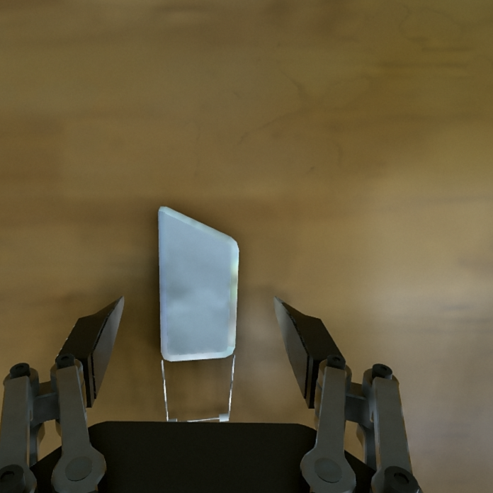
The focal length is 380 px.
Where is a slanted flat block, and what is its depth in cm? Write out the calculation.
Pixel: (188, 254)
Endpoints: (198, 221), (200, 359)
Span in the image = √((200 − 198)² + (359 − 221)²) = 138 px
Actual span ≈ 7.0 cm
Distance = focal length × actual span / span in the image = 380 × 7.0 / 138 = 19.3 cm
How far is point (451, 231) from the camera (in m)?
0.216
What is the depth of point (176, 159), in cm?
22.5
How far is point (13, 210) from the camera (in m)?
0.221
